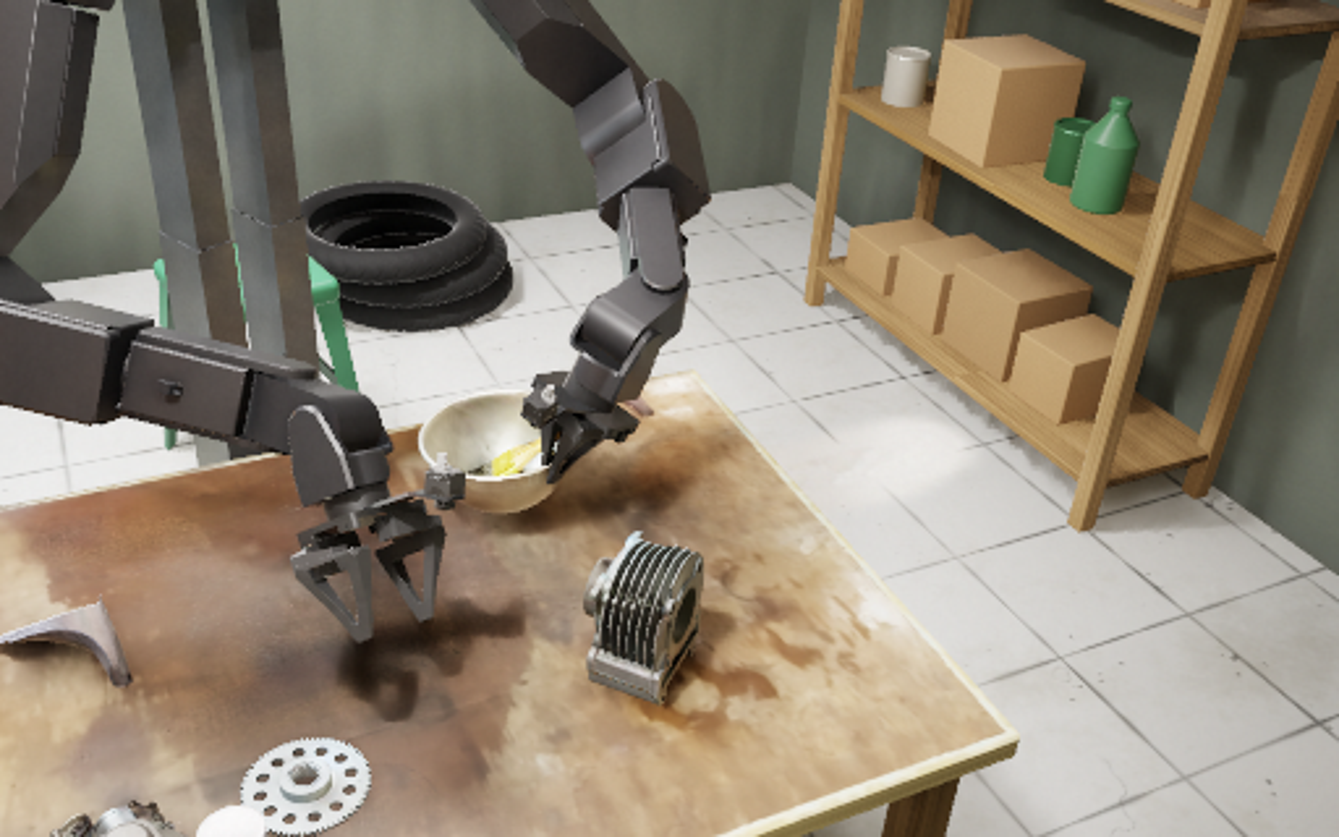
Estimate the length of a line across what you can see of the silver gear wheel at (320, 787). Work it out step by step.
Physical size ~ 10.8 cm
Edge pixels: (240, 787), (370, 787)
Size in pixels = 370 - 240 = 130 px
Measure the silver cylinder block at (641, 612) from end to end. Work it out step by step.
Physical size ~ 14.3 cm
Edge pixels: (614, 690), (665, 546)
Size in pixels = sqrt((665 - 614)**2 + (690 - 546)**2) = 153 px
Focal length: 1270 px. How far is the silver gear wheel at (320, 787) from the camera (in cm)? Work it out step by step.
Depth = focal length * physical size / size in pixels = 1270 * 10.8 / 130 = 105.5 cm
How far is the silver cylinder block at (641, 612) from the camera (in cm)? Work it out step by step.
Depth = focal length * physical size / size in pixels = 1270 * 14.3 / 153 = 118.7 cm
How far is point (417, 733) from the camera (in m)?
1.13
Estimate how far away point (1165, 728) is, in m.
2.14
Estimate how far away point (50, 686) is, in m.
1.15
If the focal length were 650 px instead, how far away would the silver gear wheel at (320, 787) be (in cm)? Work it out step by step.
Depth = focal length * physical size / size in pixels = 650 * 10.8 / 130 = 54.0 cm
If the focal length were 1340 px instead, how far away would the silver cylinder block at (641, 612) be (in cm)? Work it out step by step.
Depth = focal length * physical size / size in pixels = 1340 * 14.3 / 153 = 125.2 cm
